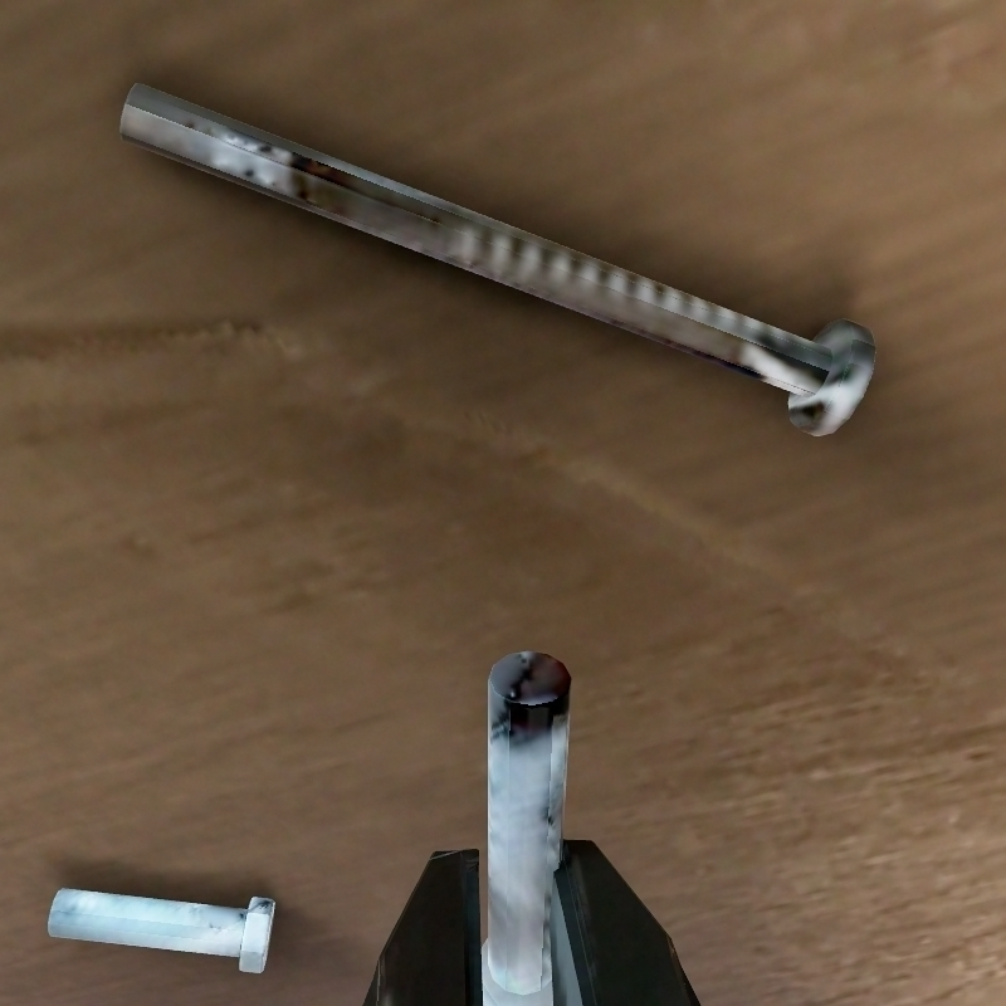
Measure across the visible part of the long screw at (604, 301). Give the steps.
Actual size ≈ 8.0 cm
Opposite edges: (127, 142), (866, 389)
Apparent size = √((866 − 127)² + (389 − 142)²) = 779 px
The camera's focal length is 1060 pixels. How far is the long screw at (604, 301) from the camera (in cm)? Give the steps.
Depth = focal length × actual size ÷ apparent size = 1060 × 8.0 ÷ 779 = 10.9 cm
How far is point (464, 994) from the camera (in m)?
0.087
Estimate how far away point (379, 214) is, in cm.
10.8
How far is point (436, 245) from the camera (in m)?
0.109
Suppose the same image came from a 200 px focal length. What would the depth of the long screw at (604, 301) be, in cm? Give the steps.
Depth = focal length × actual size ÷ apparent size = 200 × 8.0 ÷ 779 = 2.1 cm
